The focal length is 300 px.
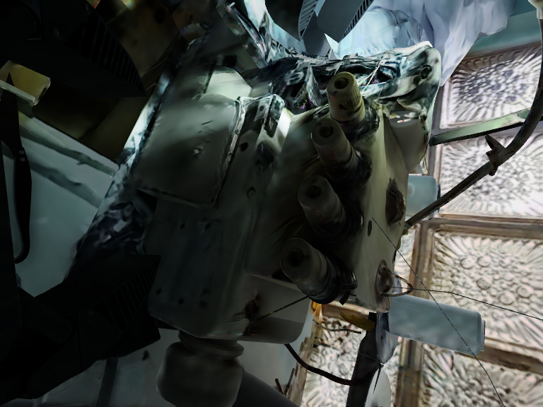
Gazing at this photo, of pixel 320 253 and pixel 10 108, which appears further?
pixel 10 108

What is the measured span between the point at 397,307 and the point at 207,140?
320 mm

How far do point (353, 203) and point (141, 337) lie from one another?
0.545 ft

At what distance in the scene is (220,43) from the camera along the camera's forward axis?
231mm

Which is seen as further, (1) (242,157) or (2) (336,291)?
(1) (242,157)

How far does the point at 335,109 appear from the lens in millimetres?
166

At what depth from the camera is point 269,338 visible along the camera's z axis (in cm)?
21.7

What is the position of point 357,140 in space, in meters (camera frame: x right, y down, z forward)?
(0.053, -0.038, 0.182)

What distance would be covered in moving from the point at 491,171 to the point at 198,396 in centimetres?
24.0

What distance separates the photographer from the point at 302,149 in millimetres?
191

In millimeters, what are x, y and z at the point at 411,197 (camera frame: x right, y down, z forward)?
(177, -8, 377)

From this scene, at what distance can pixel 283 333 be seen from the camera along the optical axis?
0.227m

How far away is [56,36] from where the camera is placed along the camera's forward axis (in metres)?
0.097

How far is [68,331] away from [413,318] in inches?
14.66

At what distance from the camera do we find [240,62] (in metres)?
0.226

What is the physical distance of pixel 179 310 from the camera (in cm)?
18.5

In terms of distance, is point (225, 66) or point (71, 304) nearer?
point (71, 304)

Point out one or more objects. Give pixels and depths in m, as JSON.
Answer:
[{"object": "dark curved rod", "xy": [530, 124], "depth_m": 0.168}]
